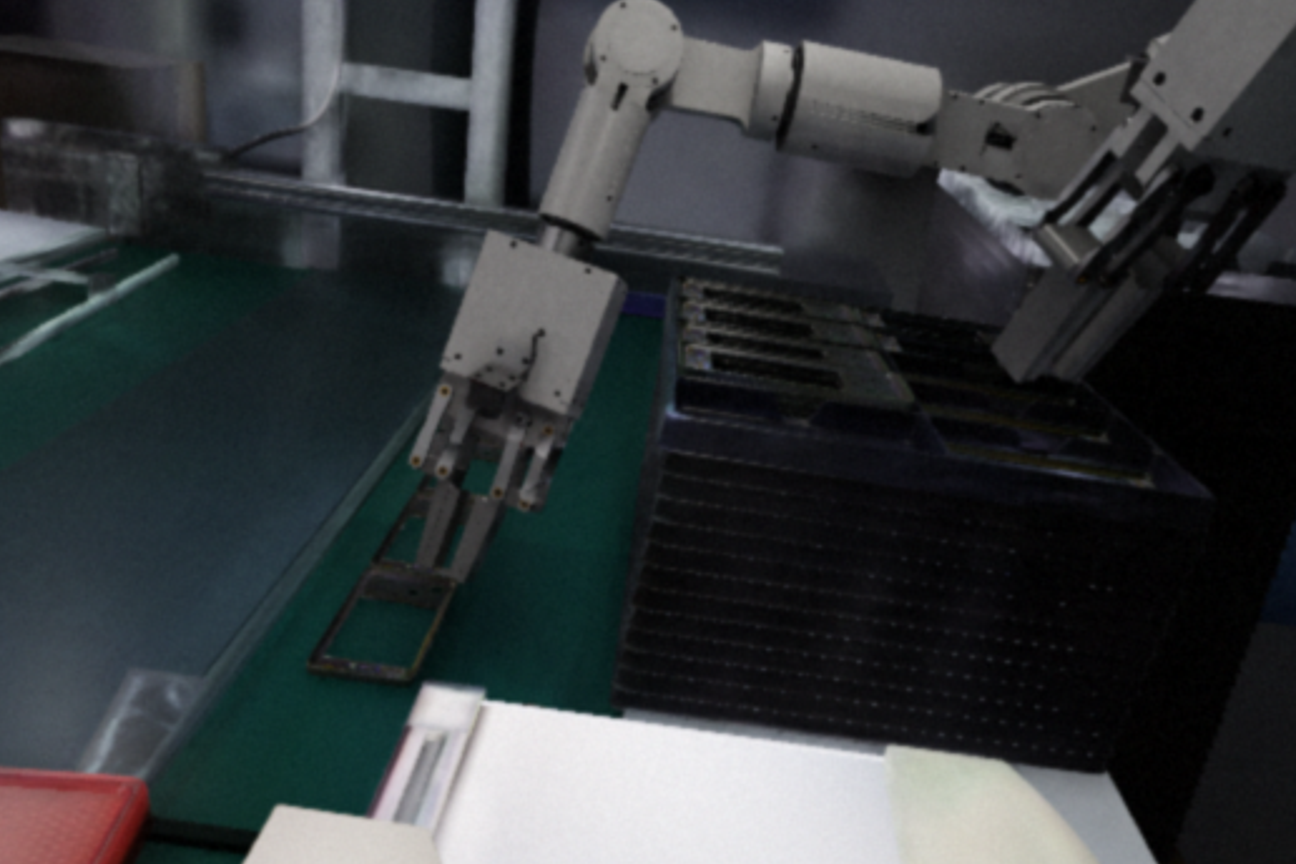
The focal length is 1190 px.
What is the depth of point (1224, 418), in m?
1.252
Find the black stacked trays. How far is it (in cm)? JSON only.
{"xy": [850, 455], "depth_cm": 75.2}
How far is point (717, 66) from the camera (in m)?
0.789
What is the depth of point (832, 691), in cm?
83.0
